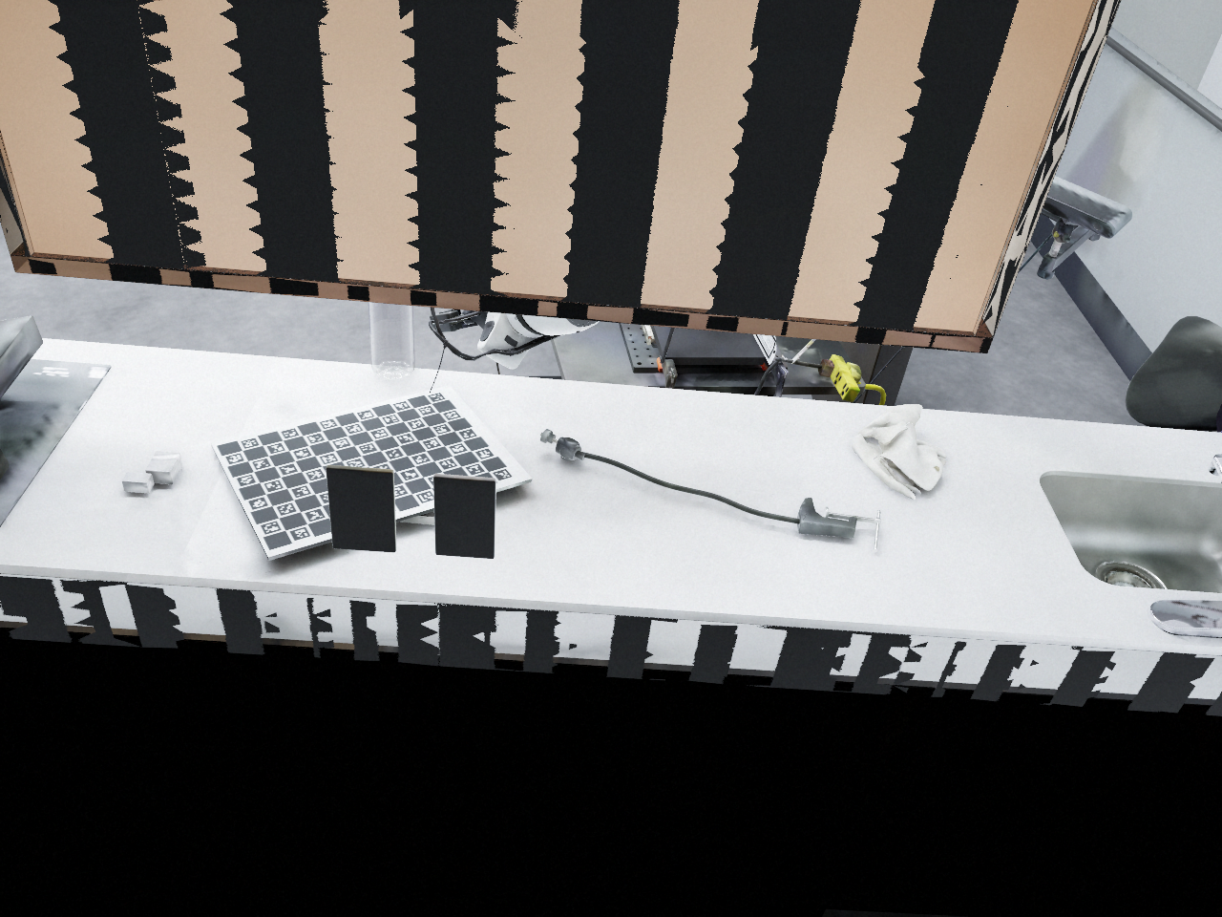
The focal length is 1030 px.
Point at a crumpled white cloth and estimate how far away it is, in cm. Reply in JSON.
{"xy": [910, 462], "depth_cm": 162.2}
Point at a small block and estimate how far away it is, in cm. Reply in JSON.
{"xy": [168, 461], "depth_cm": 146.3}
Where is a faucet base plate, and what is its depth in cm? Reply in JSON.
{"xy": [1164, 611], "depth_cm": 143.2}
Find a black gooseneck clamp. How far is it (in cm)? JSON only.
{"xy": [572, 450], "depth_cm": 156.1}
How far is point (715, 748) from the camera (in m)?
1.390
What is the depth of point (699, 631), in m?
1.247
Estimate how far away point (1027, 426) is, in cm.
178.7
